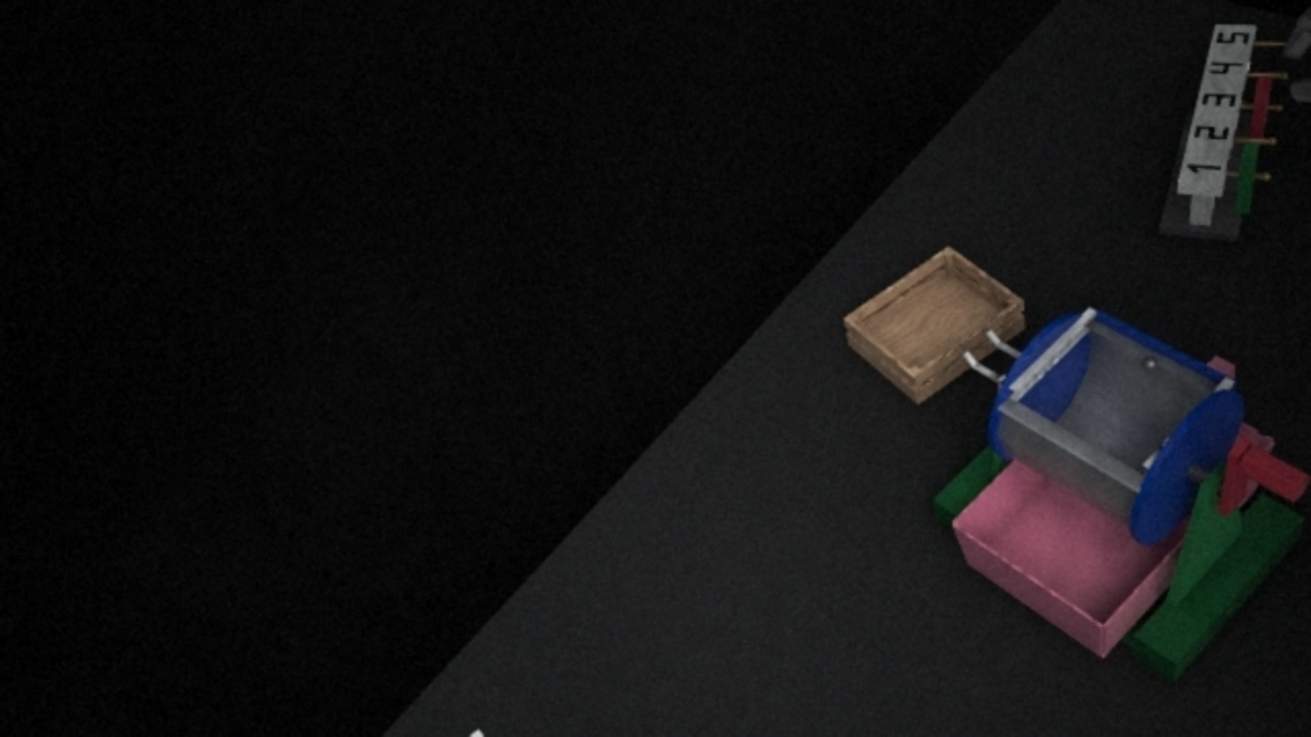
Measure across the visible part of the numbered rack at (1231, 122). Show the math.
Real size: about 18.7 cm
Edge pixels: (1204, 237), (1255, 27)
Apparent size = sqrt((1255 - 1204)^2 + (237 - 27)^2) = 216 px
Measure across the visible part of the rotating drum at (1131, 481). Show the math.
Real size: about 21.8 cm
Edge pixels: (997, 389), (1267, 575)
Apparent size = sqrt((1267 - 997)^2 + (575 - 389)^2) = 328 px
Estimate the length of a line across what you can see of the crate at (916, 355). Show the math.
Real size: about 11.9 cm
Edge pixels: (874, 366), (995, 280)
Apparent size = sqrt((995 - 874)^2 + (366 - 280)^2) = 148 px
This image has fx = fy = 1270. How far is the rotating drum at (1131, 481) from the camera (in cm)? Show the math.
Depth = focal length * real size / apparent size = 1270 * 21.8 / 328 = 84.4 cm
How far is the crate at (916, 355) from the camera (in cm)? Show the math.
Depth = focal length * real size / apparent size = 1270 * 11.9 / 148 = 102.1 cm
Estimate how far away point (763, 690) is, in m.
0.880
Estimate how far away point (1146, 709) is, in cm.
80.7
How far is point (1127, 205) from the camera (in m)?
1.083
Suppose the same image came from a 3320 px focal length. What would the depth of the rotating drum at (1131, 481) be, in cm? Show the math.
Depth = focal length * real size / apparent size = 3320 * 21.8 / 328 = 220.7 cm
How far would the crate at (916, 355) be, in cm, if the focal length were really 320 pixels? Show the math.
Depth = focal length * real size / apparent size = 320 * 11.9 / 148 = 25.7 cm
